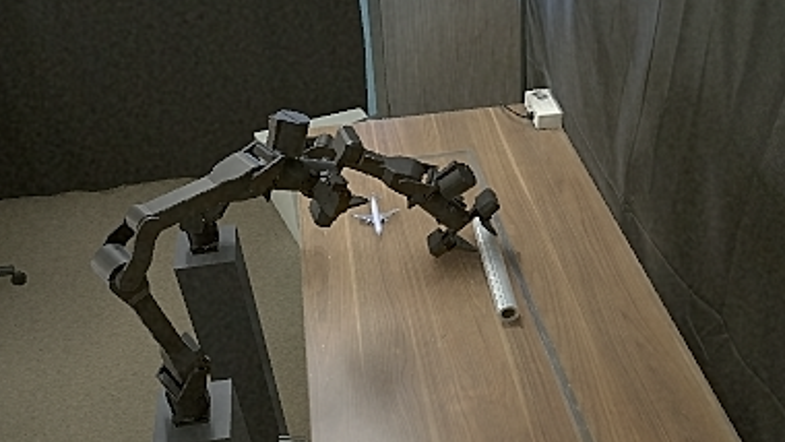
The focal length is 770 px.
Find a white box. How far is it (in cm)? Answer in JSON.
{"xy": [542, 114], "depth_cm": 207.2}
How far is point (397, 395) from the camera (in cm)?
143.8
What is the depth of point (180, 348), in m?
1.31
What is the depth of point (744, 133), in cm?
124.7
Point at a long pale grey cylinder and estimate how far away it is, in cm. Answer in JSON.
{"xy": [494, 294], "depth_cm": 158.0}
